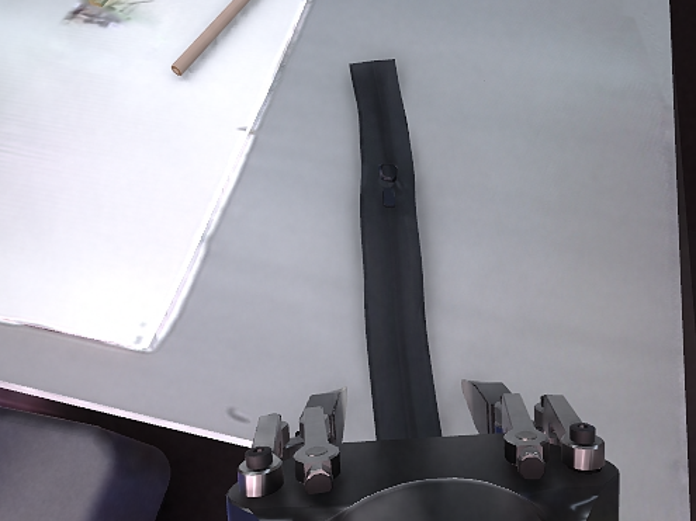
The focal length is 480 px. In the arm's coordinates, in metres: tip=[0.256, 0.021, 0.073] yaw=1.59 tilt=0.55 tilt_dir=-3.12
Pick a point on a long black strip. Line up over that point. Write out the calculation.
Long black strip: pixel (381, 100)
Where the gripper would land: (404, 390)
Error right in the image ≈ -0.002 m
Error up in the image ≈ 0.193 m
Image right, in the arm's axes = (cos(yaw), sin(yaw)) = (cos(1.59), sin(1.59)) = (-0.019, 1.000)
Image up, in the arm's axes = (-sin(yaw), cos(yaw)) = (-1.000, -0.019)
Move = error right × image right + error up × image up = -0.002 × (-0.019, 1.000) + 0.193 × (-1.000, -0.019) = (-0.193, -0.006) m
Target = tip + move = (0.256, 0.021) + (-0.193, -0.006) = (0.063, 0.015) m
Distance to move = √((-0.193)² + (-0.006)²) = 0.193 m
Already lined up (within 0.02 m)? 0.193 ≥ 0.02, so no
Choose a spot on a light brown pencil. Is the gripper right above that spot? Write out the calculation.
Light brown pencil: pixel (213, 34)
Where the gripper would land: (404, 390)
Error right in the image ≈ -0.115 m
Error up in the image ≈ 0.256 m
Image right, in the arm's axes = (cos(yaw), sin(yaw)) = (cos(1.59), sin(1.59)) = (-0.019, 1.000)
Image up, in the arm's axes = (-sin(yaw), cos(yaw)) = (-1.000, -0.019)
Move = error right × image right + error up × image up = -0.115 × (-0.019, 1.000) + 0.256 × (-1.000, -0.019) = (-0.254, -0.120) m
Target = tip + move = (0.256, 0.021) + (-0.254, -0.120) = (0.002, -0.099) m
Distance to move = √((-0.254)² + (-0.120)²) = 0.281 m
Lined up (within 0.02 m)? 0.281 ≥ 0.02, so no
